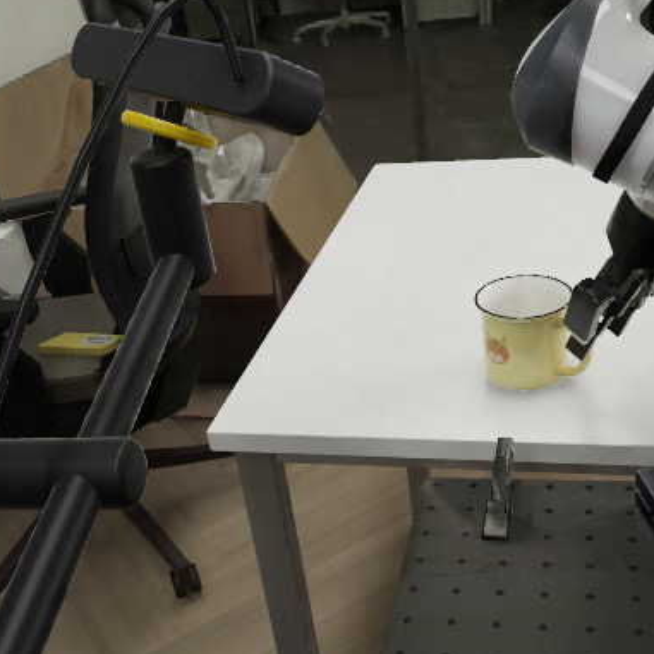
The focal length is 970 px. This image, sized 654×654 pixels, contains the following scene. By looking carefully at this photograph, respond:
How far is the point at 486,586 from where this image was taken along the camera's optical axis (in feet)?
2.19

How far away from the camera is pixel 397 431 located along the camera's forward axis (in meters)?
0.92

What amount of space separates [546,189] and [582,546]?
0.84m

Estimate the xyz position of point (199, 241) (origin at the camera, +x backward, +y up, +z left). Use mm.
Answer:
(-502, 44, 64)

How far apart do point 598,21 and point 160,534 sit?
1444mm

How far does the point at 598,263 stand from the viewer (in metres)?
1.19

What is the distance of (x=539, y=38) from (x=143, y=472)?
16.22 inches

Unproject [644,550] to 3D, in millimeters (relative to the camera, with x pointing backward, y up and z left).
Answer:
(-674, -158, -224)

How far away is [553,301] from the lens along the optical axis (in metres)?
0.97

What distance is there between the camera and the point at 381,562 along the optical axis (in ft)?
6.05

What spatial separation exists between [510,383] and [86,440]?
2.066 ft

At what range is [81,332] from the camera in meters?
1.71

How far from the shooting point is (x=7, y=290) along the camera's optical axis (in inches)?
67.77

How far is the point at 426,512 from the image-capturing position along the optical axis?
747 mm

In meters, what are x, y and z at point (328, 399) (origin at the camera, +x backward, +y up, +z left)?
(-0.986, -0.074, -0.003)

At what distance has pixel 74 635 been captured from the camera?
70.51 inches

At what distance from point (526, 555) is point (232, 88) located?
0.41m
